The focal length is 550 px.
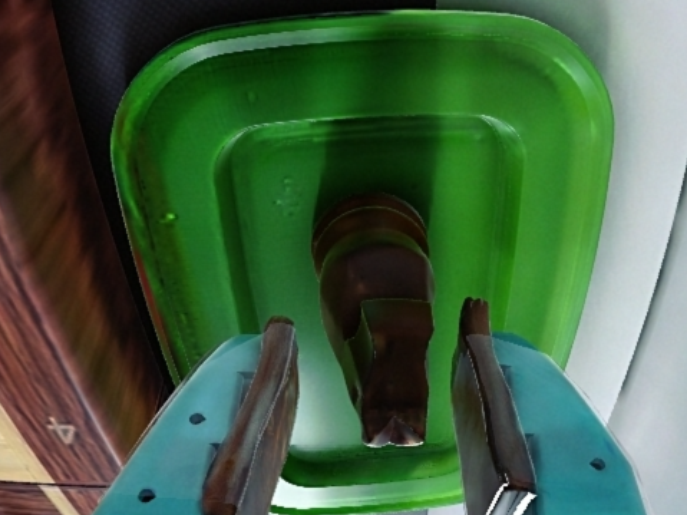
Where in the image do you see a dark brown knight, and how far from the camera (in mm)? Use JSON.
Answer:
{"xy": [360, 329], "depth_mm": 65}

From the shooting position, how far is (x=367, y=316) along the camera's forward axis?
2.39 inches

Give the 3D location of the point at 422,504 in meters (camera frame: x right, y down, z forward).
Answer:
(0.020, 0.061, 0.126)

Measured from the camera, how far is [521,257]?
0.086m

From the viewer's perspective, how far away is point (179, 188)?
0.248ft

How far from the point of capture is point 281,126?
0.078 metres

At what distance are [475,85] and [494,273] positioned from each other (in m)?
0.036

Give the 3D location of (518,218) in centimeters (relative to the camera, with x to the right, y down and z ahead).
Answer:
(2.7, -0.6, 8.2)

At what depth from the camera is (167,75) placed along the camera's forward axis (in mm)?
66

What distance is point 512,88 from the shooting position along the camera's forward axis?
0.070 meters

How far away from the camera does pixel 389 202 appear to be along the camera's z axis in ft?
0.270

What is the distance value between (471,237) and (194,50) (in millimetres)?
52

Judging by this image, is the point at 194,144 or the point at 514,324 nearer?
the point at 194,144

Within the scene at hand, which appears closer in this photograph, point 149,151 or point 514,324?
point 149,151

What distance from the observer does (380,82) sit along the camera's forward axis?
0.225ft

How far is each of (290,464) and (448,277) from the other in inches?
2.32

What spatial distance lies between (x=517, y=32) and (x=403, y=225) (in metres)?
0.032
